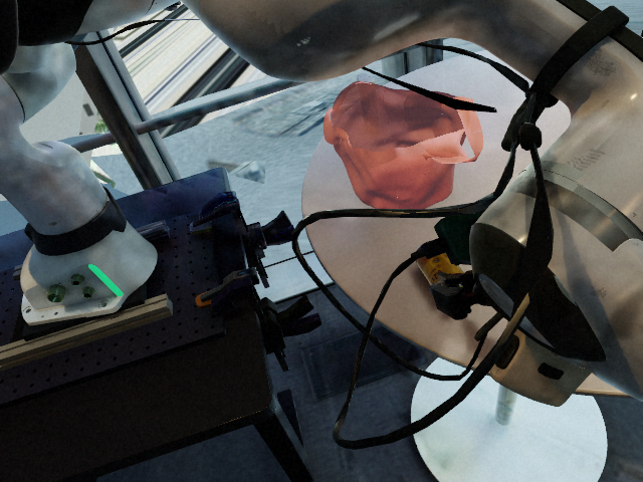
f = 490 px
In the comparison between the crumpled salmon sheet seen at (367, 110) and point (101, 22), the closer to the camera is point (101, 22).
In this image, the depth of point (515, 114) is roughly 0.321 m.
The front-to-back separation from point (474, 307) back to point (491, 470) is 0.813 m.
